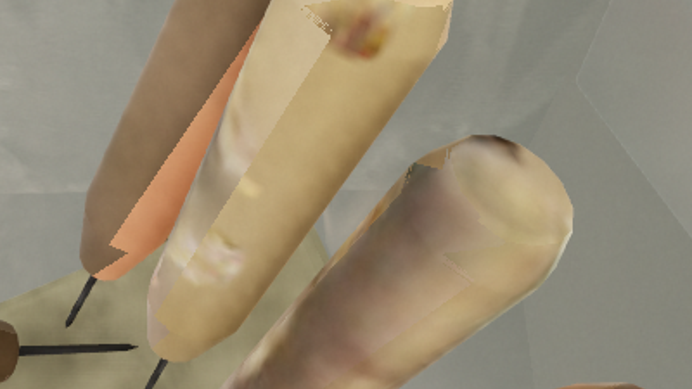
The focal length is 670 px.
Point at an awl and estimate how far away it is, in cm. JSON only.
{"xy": [426, 274], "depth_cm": 6.8}
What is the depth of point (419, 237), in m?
0.067
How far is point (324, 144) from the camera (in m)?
0.086
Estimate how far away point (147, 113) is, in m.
0.120
